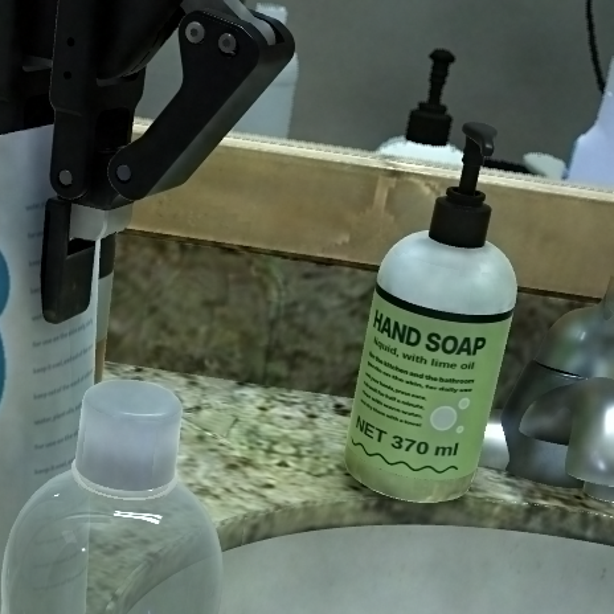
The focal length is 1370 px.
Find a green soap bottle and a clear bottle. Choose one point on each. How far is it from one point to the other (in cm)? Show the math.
Green soap bottle: at (437, 405), depth: about 65.5 cm
Clear bottle: at (91, 581), depth: about 34.1 cm
Offset in the image plane: about 15.0 cm
Depth offset = 65.5 - 34.1 = 31.4 cm
Straight-line distance = sqrt(offset in the image plane^2 + depth offset^2) = sqrt(15.0^2 + 31.4^2) = 34.8 cm
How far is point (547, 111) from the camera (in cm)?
74.1
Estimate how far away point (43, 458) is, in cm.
42.3
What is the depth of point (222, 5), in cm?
36.0
